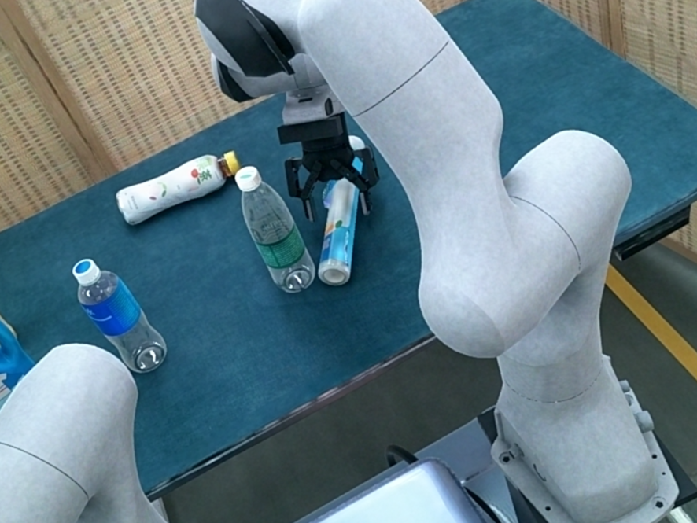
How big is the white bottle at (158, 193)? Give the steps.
Real span: about 20.1 cm
Opposite edges: (120, 210), (228, 165)
Span in the image = sqrt((228 - 120)^2 + (210 - 165)^2) = 117 px
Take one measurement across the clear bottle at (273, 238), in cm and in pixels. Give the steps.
Real span: about 6.4 cm
Opposite edges: (257, 247), (297, 227)
Span in the image = sqrt((297 - 257)^2 + (247 - 227)^2) = 45 px
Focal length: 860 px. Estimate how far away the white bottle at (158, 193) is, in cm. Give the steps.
Distance = focal length * real span / span in the image = 860 * 20.1 / 117 = 147.7 cm
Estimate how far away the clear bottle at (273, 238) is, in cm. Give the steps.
Distance = focal length * real span / span in the image = 860 * 6.4 / 45 = 122.3 cm
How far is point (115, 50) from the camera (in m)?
1.783
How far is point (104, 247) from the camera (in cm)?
151.4
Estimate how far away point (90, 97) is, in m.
1.820
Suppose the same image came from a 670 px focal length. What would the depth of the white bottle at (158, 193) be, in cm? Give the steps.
Distance = focal length * real span / span in the image = 670 * 20.1 / 117 = 115.1 cm
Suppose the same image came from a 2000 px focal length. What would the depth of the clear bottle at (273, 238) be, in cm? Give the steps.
Distance = focal length * real span / span in the image = 2000 * 6.4 / 45 = 284.4 cm
